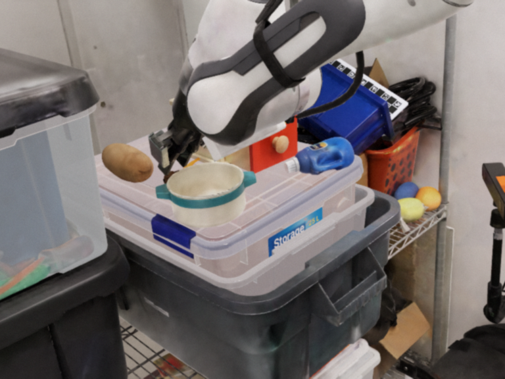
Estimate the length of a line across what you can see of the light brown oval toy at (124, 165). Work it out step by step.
Physical span ≈ 6.2 cm
Opposite edges: (117, 176), (136, 148)
Apparent span = √((136 − 117)² + (176 − 148)²) = 34 px
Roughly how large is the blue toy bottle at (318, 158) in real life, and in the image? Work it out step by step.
Physical span ≈ 12.6 cm
Opposite edges: (284, 169), (352, 148)
Apparent span = √((352 − 284)² + (169 − 148)²) = 71 px
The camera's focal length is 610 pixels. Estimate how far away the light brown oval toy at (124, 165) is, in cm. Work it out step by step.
Distance = focal length × physical span / apparent span = 610 × 6.2 / 34 = 111.2 cm
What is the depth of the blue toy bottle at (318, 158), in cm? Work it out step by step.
Distance = focal length × physical span / apparent span = 610 × 12.6 / 71 = 108.3 cm
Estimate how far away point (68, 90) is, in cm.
82.3
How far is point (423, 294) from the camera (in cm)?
189.2
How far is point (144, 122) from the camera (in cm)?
224.1
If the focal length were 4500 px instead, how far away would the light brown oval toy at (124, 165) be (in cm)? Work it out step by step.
Distance = focal length × physical span / apparent span = 4500 × 6.2 / 34 = 820.6 cm
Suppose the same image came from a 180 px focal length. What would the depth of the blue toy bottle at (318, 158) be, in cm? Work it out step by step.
Distance = focal length × physical span / apparent span = 180 × 12.6 / 71 = 31.9 cm
